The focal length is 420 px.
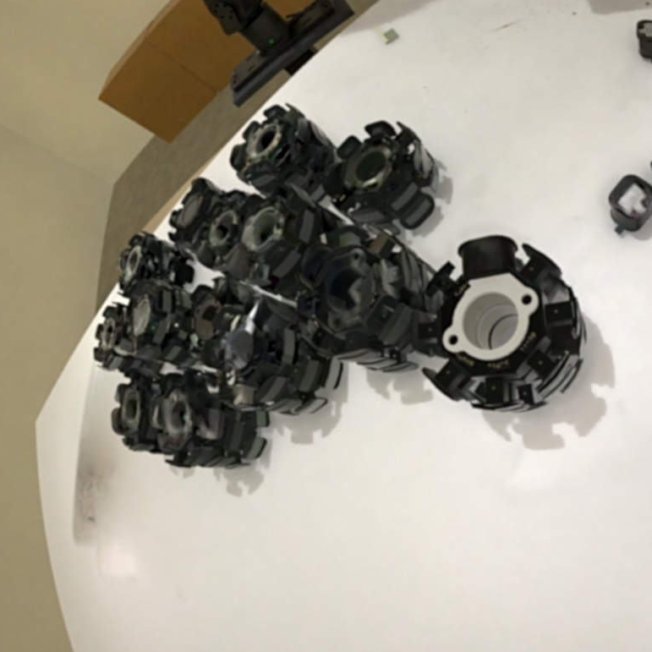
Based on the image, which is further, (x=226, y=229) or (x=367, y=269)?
(x=226, y=229)

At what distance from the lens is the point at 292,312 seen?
299mm

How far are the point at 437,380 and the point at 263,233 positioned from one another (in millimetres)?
201

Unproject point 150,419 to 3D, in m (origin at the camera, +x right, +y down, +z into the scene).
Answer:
(-0.159, 0.086, 0.350)

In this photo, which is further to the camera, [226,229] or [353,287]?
[226,229]

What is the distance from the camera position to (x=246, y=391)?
0.951ft

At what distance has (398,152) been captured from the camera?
284 mm

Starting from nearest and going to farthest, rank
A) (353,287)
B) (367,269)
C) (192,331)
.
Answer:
1. (367,269)
2. (353,287)
3. (192,331)

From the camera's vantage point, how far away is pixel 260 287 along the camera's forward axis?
1.091ft

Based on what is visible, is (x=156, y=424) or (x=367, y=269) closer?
(x=367, y=269)

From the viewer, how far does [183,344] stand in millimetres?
389

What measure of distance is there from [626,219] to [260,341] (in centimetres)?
24.9

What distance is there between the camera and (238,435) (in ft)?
1.070

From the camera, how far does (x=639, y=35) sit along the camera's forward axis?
0.627 ft

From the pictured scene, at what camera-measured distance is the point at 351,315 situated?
0.240 metres

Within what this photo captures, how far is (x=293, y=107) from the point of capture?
33.5 centimetres

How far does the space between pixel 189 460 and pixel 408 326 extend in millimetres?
201

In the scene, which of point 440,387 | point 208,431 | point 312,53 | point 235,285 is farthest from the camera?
point 312,53

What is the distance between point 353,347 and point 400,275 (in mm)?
49

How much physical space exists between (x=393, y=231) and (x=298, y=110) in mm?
148

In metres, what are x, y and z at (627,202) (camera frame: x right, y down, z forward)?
(0.176, -0.070, 0.190)

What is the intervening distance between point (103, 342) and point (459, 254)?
1.449ft

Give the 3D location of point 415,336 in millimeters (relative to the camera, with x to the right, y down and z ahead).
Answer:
(46, 5, 210)
